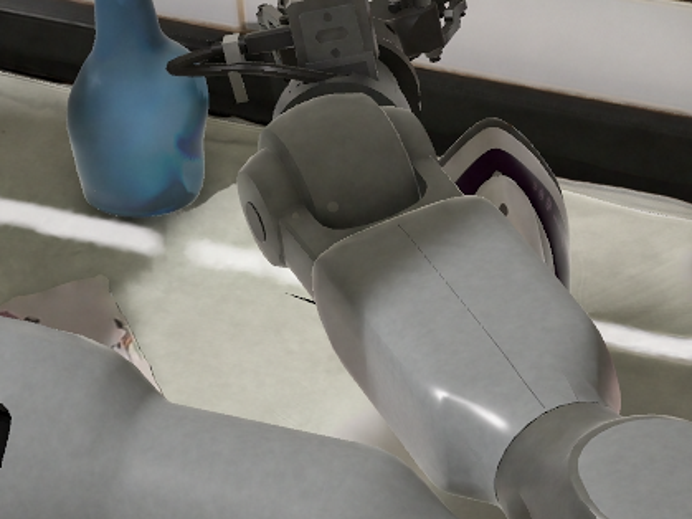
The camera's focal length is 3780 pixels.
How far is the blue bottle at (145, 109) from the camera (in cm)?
252.0
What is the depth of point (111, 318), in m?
2.480
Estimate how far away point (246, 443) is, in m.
1.701
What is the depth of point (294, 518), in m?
1.679
